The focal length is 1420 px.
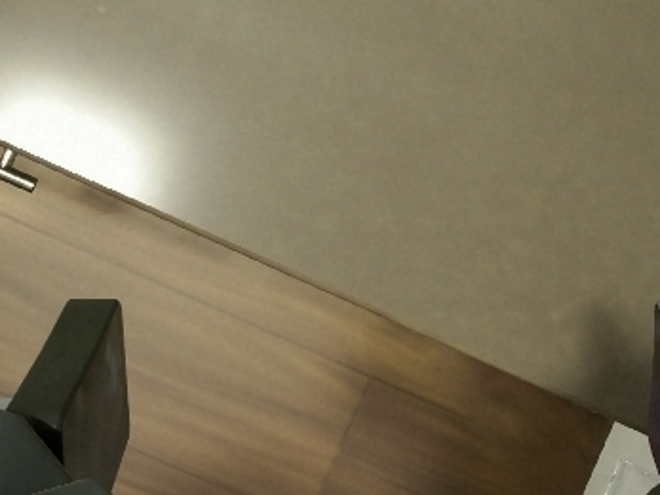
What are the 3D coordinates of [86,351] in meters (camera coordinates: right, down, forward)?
(-0.030, 0.013, 0.177)

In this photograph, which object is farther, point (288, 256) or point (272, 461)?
point (272, 461)

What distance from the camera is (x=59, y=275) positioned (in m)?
1.339

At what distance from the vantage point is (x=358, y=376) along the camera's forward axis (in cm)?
136.1

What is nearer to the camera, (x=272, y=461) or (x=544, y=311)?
(x=544, y=311)

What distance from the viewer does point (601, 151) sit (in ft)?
1.408

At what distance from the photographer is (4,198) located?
1.334 meters

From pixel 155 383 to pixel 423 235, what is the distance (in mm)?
950

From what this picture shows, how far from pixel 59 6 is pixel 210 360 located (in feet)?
3.121

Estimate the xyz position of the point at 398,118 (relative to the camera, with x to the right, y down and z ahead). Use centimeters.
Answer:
(2.1, -3.8, 42.4)

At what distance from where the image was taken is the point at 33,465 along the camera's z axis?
14.5 cm

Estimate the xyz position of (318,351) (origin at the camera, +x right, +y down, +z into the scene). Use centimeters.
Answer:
(-1.1, 9.9, 135.8)

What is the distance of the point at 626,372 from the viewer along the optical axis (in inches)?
16.95

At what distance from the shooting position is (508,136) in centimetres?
42.7

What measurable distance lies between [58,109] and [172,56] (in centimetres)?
3.7

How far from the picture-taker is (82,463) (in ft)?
0.560

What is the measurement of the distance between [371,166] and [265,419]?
953 millimetres

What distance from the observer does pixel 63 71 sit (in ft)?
1.367

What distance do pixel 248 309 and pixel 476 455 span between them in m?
0.262

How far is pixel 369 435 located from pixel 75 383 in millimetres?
1208
